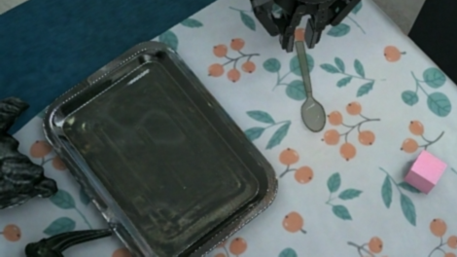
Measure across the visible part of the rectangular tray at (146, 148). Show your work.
True size: about 26.3 cm
Edge pixels: (97, 71), (224, 241)
Apparent size = sqrt((224 - 97)^2 + (241 - 71)^2) = 212 px
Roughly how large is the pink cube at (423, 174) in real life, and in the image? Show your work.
True size: about 4.7 cm
Edge pixels: (415, 187), (435, 156)
Apparent size = sqrt((435 - 415)^2 + (187 - 156)^2) = 37 px
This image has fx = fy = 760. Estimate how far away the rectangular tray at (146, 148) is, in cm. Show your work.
Distance from the camera = focal length * true size / apparent size = 760 * 26.3 / 212 = 94.3 cm
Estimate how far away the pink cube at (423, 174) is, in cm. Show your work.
Distance from the camera = focal length * true size / apparent size = 760 * 4.7 / 37 = 96.5 cm
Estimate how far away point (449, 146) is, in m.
0.983
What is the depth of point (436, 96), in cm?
101.6
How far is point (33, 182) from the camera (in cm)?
86.1
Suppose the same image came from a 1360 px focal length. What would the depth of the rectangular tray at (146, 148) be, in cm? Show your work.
Distance from the camera = focal length * true size / apparent size = 1360 * 26.3 / 212 = 168.7 cm
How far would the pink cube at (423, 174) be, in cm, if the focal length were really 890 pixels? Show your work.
Distance from the camera = focal length * true size / apparent size = 890 * 4.7 / 37 = 113.1 cm
